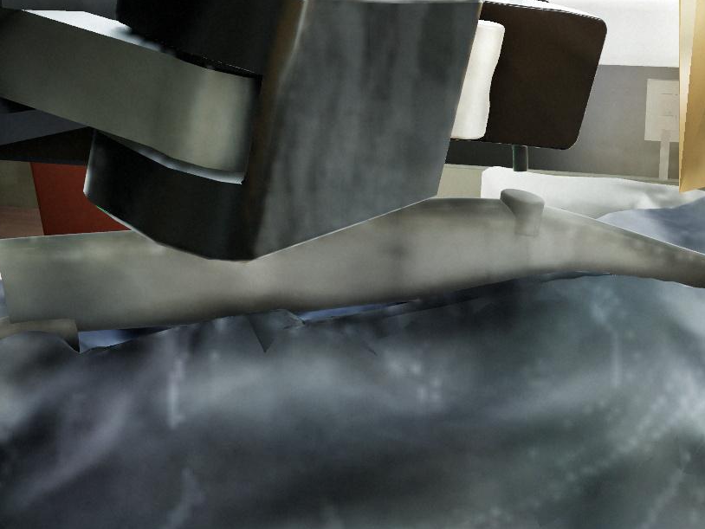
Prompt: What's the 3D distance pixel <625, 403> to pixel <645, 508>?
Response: 17 mm

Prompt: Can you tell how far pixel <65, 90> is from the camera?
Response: 134 mm

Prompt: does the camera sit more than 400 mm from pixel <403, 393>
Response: nope

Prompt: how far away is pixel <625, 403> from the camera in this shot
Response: 220 mm

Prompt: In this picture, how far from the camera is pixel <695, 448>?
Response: 223 mm

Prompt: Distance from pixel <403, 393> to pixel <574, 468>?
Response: 30 mm

